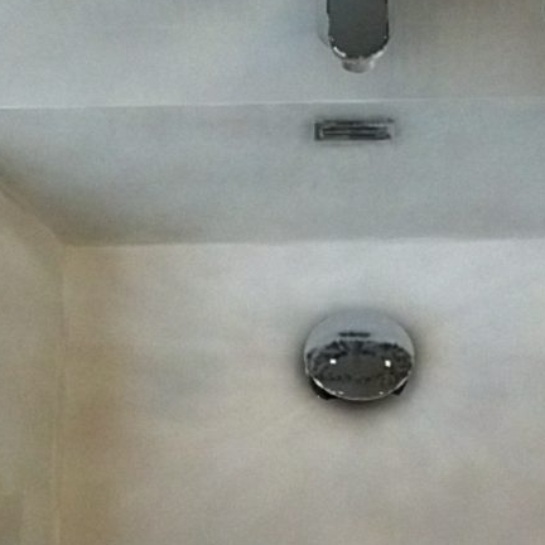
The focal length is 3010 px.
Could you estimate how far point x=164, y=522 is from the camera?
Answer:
Roughly 181 cm.
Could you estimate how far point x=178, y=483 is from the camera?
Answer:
Roughly 183 cm.
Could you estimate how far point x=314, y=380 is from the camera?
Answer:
Roughly 187 cm.
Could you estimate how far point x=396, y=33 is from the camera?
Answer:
Roughly 189 cm.
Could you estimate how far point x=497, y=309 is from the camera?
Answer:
Roughly 191 cm.
